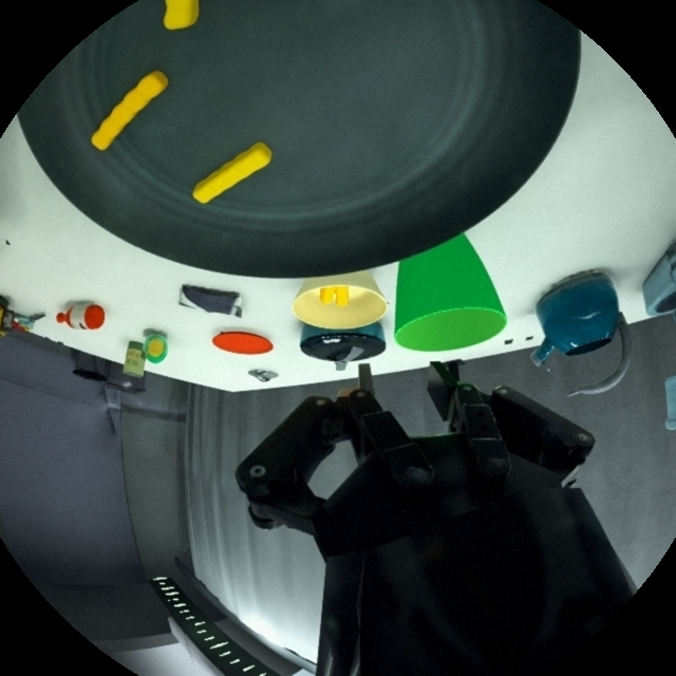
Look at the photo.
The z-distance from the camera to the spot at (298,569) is 101.2cm.
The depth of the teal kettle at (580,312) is 21.0cm.
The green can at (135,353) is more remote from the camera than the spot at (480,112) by 32.2cm.
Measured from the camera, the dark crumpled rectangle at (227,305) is 28.6cm away.
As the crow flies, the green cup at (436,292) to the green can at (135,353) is 51.0cm.
